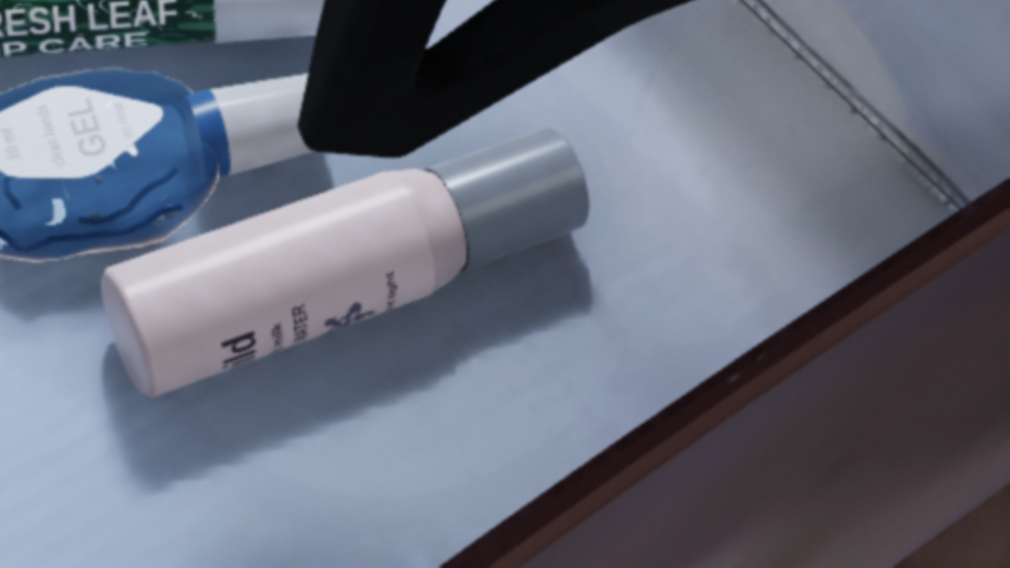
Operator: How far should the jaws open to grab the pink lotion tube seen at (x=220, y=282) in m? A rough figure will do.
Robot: 0.02
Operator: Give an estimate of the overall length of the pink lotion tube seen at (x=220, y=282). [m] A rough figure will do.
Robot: 0.05
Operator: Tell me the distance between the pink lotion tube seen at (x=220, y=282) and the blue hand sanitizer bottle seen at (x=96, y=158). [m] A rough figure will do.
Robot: 0.03
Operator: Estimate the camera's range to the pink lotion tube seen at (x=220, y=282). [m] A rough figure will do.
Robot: 0.31
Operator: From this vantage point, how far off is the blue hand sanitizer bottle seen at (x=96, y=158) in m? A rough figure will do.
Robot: 0.32
